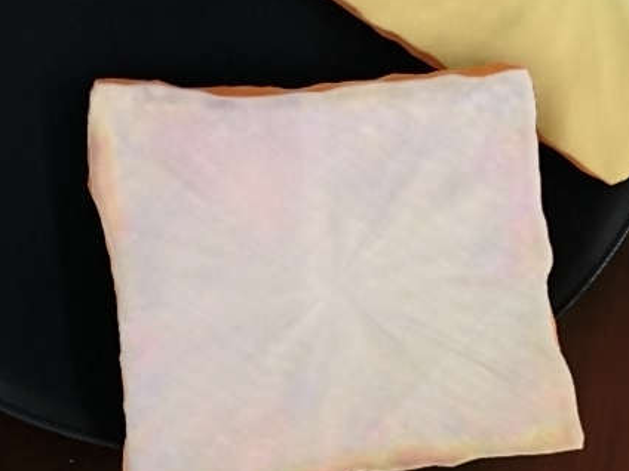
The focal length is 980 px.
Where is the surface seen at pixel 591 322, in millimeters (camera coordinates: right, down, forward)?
(85, 27, 299)

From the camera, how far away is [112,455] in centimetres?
29.6

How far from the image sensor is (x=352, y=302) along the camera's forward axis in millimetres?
258

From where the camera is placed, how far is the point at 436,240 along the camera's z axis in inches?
10.00

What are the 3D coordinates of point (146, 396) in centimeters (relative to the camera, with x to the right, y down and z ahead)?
(-4.3, 4.1, 25.9)

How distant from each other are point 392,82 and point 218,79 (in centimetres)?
5.1

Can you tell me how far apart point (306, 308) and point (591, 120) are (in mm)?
91

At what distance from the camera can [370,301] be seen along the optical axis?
25.7cm

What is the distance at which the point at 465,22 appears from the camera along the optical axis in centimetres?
25.2

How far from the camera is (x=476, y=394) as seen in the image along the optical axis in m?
0.263

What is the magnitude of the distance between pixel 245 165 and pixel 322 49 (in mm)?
42

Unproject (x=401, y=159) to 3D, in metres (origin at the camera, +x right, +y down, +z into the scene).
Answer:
(0.022, -0.020, 0.249)

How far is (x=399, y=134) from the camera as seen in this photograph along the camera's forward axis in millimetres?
247

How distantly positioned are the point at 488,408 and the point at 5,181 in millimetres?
144

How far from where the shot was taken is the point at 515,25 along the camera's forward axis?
251mm

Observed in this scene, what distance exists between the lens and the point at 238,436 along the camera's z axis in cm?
26.2

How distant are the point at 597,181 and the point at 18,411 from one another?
0.171m
